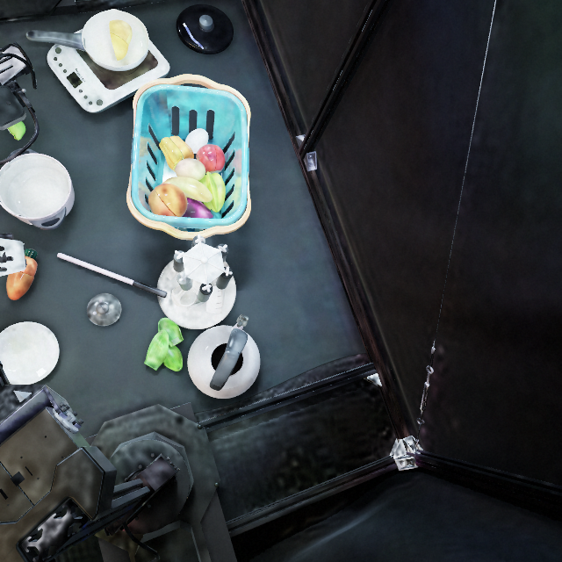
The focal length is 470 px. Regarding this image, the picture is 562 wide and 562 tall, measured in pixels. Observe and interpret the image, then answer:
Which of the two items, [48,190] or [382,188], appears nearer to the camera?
[382,188]

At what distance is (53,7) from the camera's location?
0.872 meters

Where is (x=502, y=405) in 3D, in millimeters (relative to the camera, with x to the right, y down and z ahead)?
(274, 153, 585)

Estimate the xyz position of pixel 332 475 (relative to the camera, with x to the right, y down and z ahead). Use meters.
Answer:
(0.089, 0.339, 0.825)

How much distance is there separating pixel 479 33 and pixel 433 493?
0.592m

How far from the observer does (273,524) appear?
0.941 meters

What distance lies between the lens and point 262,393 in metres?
0.832

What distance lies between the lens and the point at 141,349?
80.8cm

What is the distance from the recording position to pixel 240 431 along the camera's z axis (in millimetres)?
811

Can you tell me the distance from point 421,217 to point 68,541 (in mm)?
530

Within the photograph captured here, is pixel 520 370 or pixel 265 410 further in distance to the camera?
pixel 265 410

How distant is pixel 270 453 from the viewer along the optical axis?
0.813 m

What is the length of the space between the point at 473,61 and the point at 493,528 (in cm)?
49.9

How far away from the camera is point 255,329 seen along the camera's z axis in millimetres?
854

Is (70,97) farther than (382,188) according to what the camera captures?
Yes

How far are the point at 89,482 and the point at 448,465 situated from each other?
1.792 ft

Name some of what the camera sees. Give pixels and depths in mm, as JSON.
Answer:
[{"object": "teal basket", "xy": [152, 97], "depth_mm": 785}, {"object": "black round lid", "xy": [205, 19], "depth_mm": 940}, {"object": "red toy fruit", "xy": [205, 153], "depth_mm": 854}]

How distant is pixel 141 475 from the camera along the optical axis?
569 millimetres
